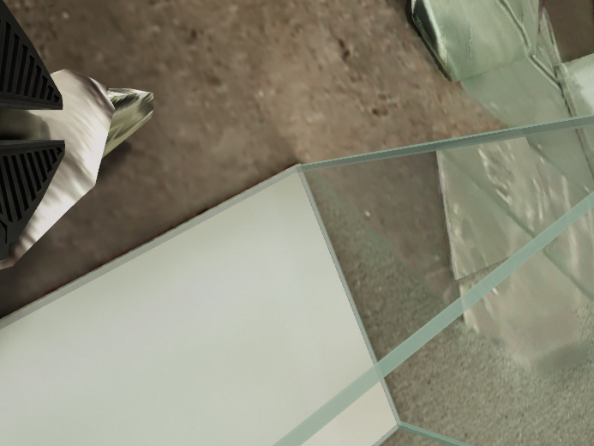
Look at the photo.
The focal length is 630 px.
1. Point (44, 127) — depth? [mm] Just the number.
207
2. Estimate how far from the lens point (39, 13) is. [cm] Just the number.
40.2
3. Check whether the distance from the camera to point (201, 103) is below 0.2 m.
No.
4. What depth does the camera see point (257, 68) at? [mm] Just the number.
495
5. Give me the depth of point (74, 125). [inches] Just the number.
8.8
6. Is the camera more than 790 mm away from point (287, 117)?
No.
